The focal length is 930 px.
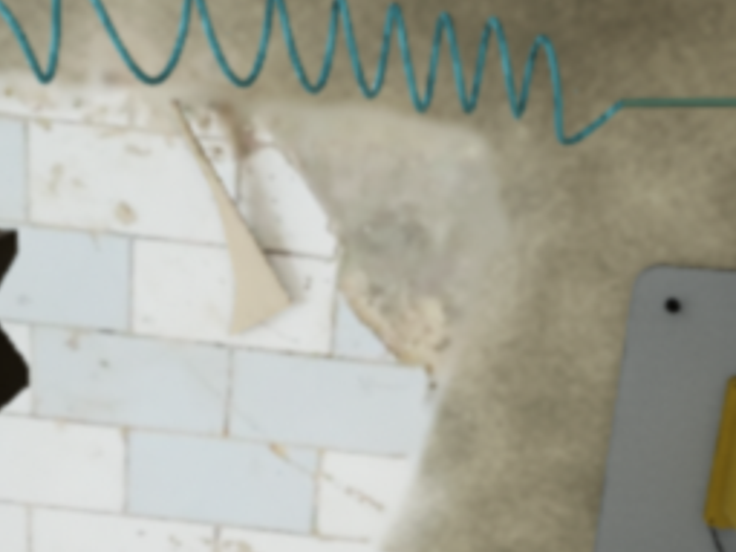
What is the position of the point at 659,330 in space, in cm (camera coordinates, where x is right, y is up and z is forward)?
(34.3, -6.5, 108.1)

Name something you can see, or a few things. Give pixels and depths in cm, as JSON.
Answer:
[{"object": "beige scrap", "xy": [255, 302], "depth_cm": 111.4}]

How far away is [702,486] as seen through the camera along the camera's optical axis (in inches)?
44.17

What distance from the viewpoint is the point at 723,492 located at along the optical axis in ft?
3.640

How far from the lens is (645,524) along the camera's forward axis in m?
1.138

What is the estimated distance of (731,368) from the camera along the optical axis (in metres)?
1.086

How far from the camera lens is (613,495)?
3.711ft

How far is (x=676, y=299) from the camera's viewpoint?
1.071m

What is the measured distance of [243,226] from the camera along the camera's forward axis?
3.592ft

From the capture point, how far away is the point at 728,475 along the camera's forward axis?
3.612 ft
